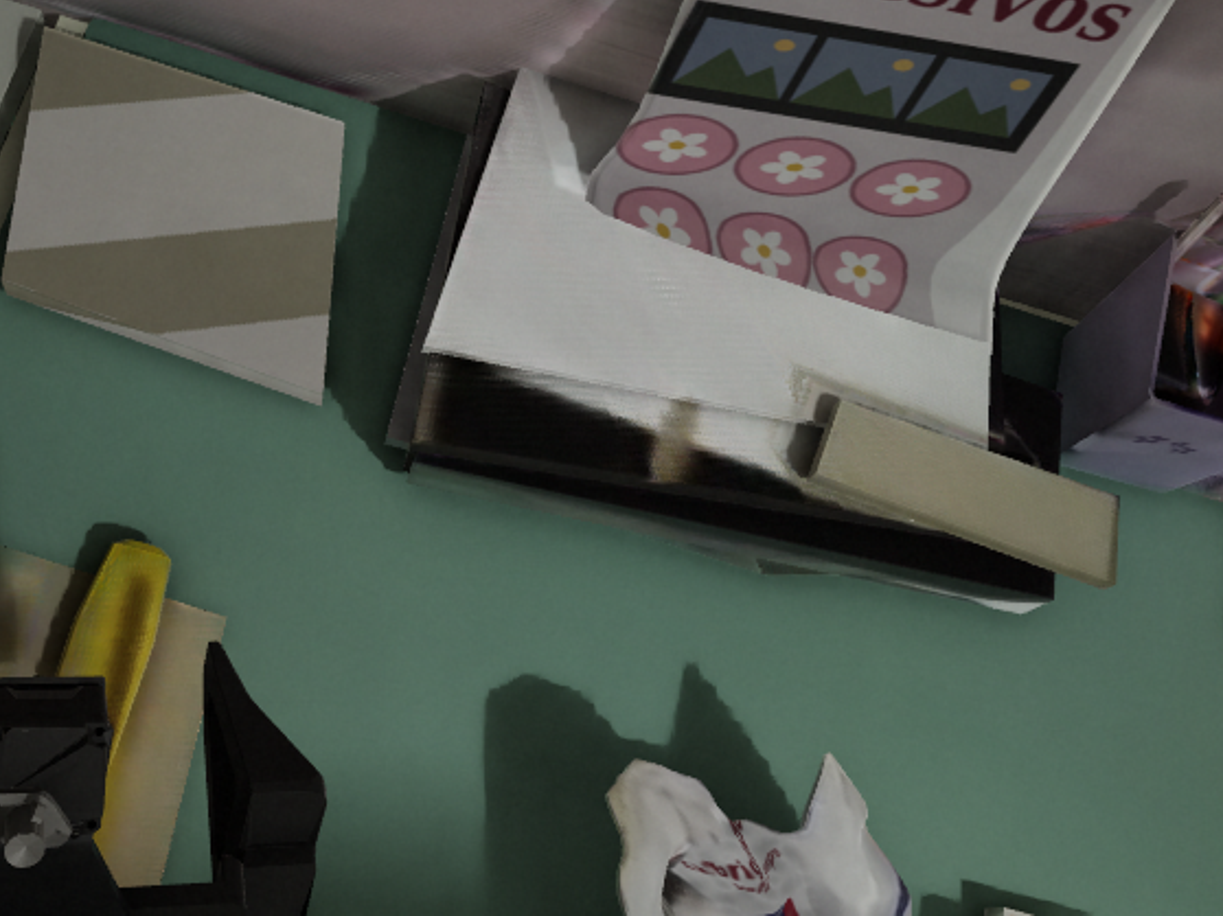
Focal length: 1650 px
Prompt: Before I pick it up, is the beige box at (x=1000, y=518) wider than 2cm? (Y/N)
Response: Y.

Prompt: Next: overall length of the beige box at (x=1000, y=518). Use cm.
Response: 12.1

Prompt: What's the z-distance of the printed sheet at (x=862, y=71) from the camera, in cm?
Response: 58.4

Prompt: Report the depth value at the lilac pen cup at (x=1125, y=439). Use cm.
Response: 67.3

